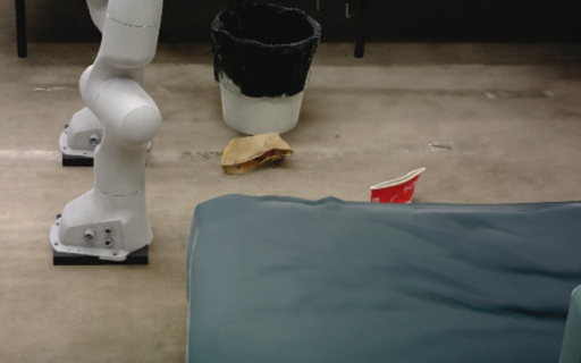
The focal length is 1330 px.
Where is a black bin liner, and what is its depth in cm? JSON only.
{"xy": [281, 50], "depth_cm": 324.4}
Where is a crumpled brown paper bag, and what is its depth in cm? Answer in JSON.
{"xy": [250, 154], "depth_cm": 323.5}
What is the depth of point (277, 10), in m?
3.463
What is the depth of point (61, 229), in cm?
287.2
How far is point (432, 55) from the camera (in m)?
3.893
